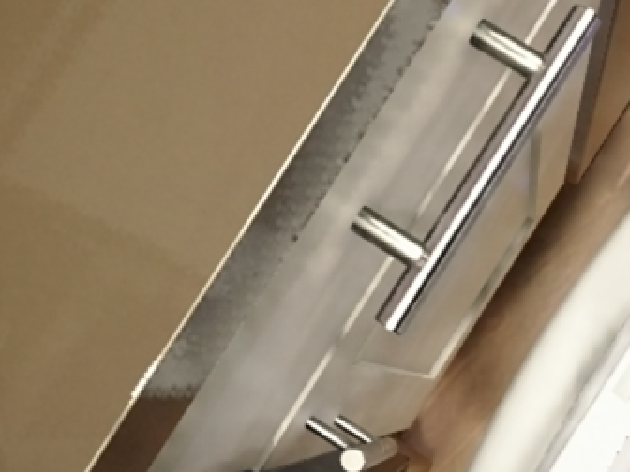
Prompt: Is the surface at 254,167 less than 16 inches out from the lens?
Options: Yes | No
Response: Yes

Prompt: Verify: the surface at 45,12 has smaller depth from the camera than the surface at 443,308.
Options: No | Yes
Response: Yes

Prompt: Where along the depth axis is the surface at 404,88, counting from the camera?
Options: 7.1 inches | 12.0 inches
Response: 12.0 inches

